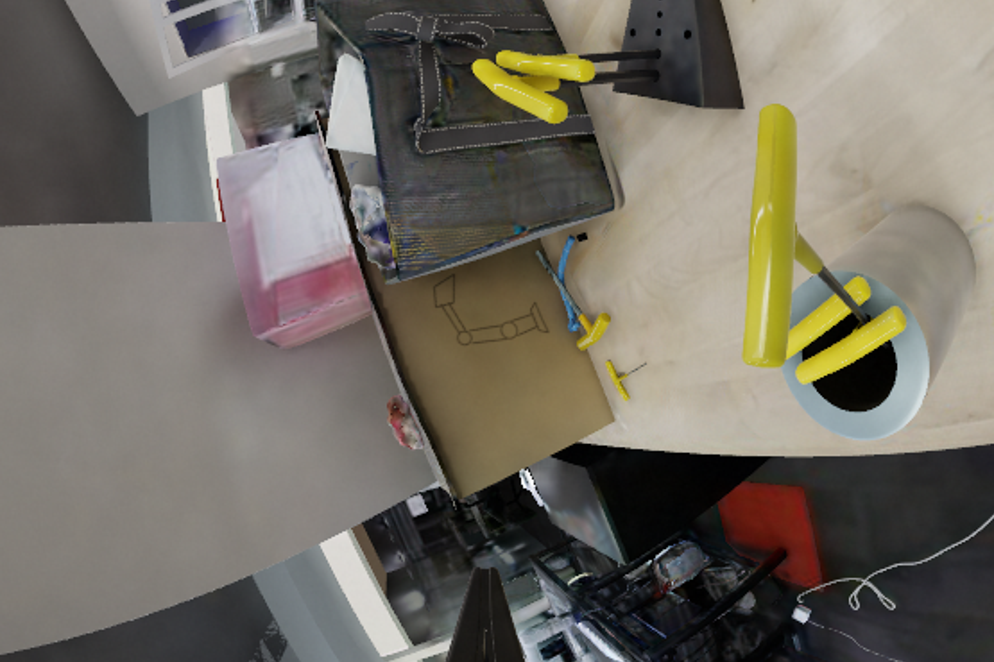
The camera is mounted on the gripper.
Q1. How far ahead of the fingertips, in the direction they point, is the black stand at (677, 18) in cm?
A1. 30.7 centimetres

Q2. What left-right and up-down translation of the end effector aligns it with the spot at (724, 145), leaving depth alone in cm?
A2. 23.6 centimetres to the right, 13.1 centimetres up

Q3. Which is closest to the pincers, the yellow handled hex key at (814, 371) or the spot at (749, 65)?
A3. The yellow handled hex key at (814, 371)

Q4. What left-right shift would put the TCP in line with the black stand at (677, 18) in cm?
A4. 17.6 centimetres to the right

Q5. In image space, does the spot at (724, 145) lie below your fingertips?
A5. Nope

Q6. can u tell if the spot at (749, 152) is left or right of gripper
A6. Right

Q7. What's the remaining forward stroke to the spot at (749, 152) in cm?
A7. 30.3 centimetres

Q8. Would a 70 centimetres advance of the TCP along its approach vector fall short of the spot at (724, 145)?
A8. Nope

